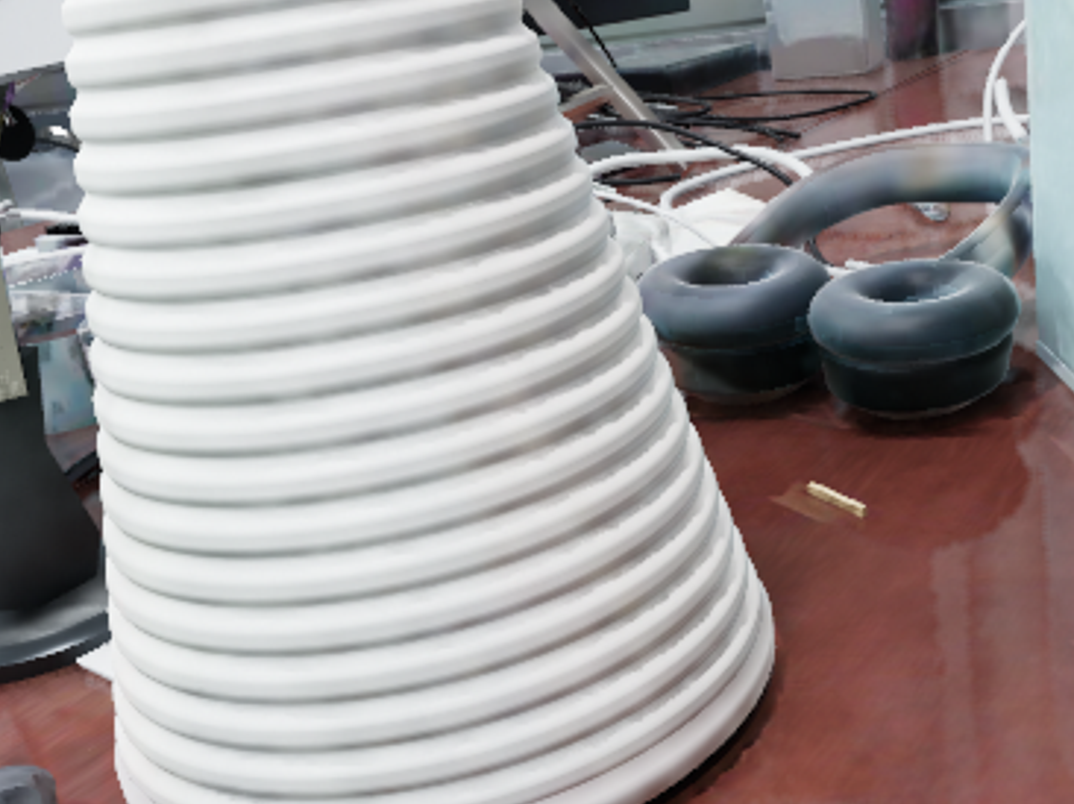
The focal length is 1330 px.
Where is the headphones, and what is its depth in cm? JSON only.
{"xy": [732, 312], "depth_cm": 50.3}
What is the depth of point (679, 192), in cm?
98.6
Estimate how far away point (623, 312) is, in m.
0.301
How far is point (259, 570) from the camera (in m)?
0.269
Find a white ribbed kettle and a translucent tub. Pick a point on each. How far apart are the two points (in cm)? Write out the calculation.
White ribbed kettle: pixel (415, 638), depth ≈ 27.0 cm
Translucent tub: pixel (837, 24), depth ≈ 153.1 cm
Offset across the image ≈ 62.2 cm
Depth offset = 153.1 - 27.0 = 126.1 cm
Distance = √(offset across the image² + depth offset²) = √(62.2² + 126.1²) = 140.6 cm
